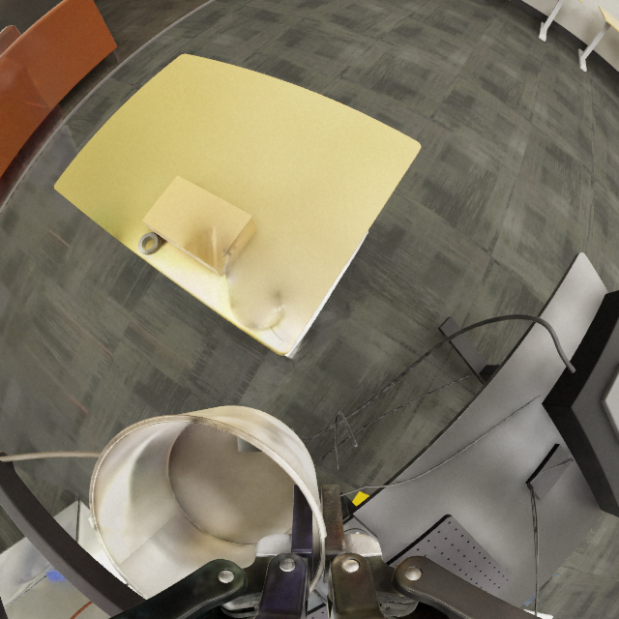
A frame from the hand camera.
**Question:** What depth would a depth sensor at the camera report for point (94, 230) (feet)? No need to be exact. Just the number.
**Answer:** 4

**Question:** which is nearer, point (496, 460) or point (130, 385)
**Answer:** point (496, 460)

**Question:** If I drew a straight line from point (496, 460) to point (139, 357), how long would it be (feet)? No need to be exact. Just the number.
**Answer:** 4

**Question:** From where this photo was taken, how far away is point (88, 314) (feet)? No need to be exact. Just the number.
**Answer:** 4

